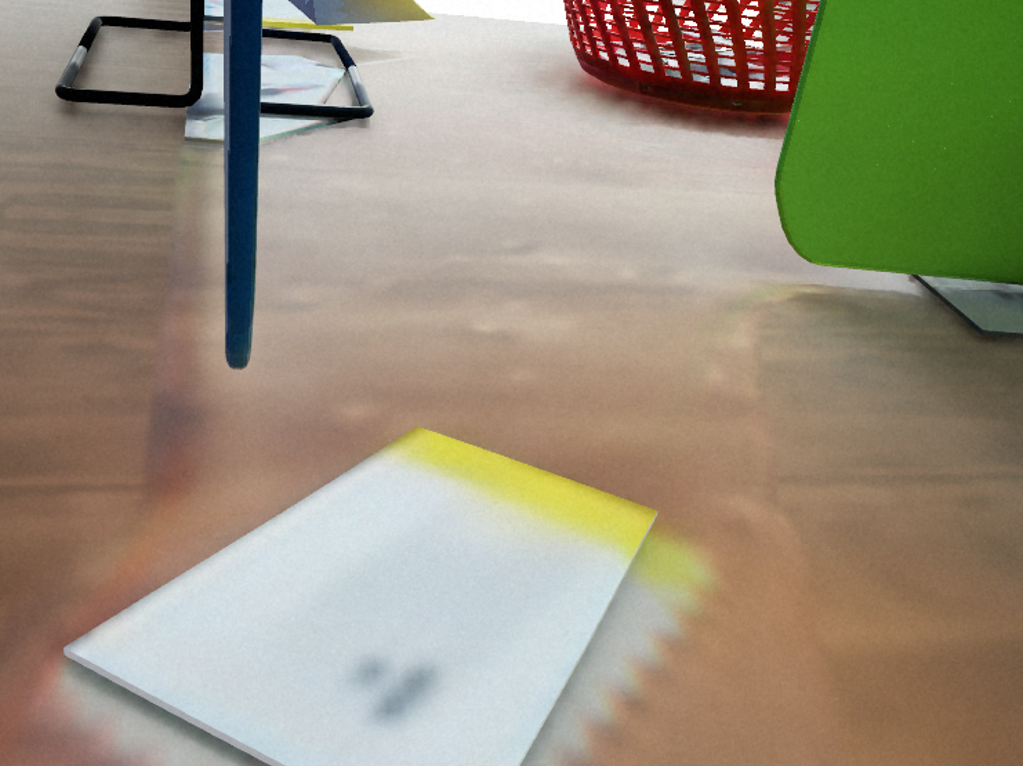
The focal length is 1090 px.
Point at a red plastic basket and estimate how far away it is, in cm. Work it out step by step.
Location: (718, 95)
Edges: (570, 37), (805, 37)
Apparent size = 805 - 570 = 235 px
Actual size ≈ 10.1 cm
Depth = focal length × actual size / apparent size = 1090 × 10.1 / 235 = 46.8 cm
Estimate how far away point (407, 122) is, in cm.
38.2
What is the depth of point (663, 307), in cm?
25.6
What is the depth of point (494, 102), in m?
0.42
